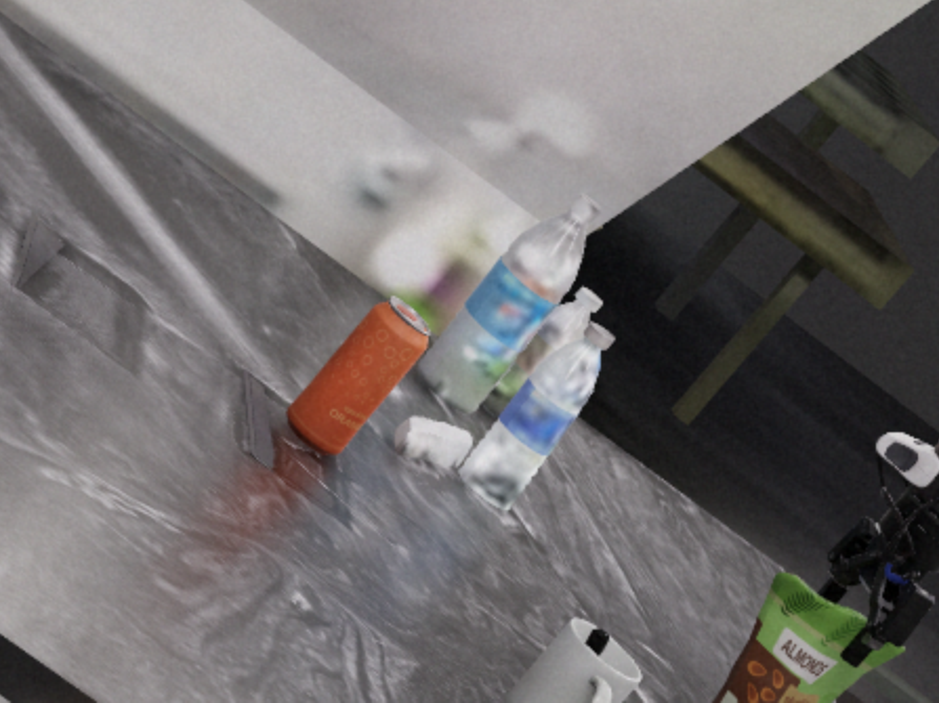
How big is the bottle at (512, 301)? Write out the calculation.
Physical size ≈ 24.9 cm
Opposite edges: (439, 397), (578, 216)
Size in pixels = √((578 − 439)² + (397 − 216)²) = 228 px
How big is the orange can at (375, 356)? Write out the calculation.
Physical size ≈ 16.4 cm
Opposite edges: (304, 442), (414, 310)
Size in pixels = √((414 − 304)² + (442 − 310)²) = 172 px
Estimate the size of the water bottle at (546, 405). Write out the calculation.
Physical size ≈ 19.7 cm
Opposite edges: (479, 497), (592, 342)
Size in pixels = √((592 − 479)² + (497 − 342)²) = 192 px
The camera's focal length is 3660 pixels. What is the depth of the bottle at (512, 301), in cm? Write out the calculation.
Depth = focal length × physical size ÷ size in pixels = 3660 × 24.9 ÷ 228 = 399.7 cm
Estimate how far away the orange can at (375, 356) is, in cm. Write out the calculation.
Depth = focal length × physical size ÷ size in pixels = 3660 × 16.4 ÷ 172 = 349.0 cm
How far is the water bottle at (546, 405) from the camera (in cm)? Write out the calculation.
Depth = focal length × physical size ÷ size in pixels = 3660 × 19.7 ÷ 192 = 375.5 cm
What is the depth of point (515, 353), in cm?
396.9
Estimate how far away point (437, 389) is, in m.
3.97
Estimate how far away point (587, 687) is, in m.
3.21
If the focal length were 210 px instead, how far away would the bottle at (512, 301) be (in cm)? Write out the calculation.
Depth = focal length × physical size ÷ size in pixels = 210 × 24.9 ÷ 228 = 22.9 cm
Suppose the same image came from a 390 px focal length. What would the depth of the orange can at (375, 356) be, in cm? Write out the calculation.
Depth = focal length × physical size ÷ size in pixels = 390 × 16.4 ÷ 172 = 37.2 cm
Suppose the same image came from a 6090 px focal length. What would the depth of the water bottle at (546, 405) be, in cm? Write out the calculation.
Depth = focal length × physical size ÷ size in pixels = 6090 × 19.7 ÷ 192 = 624.9 cm
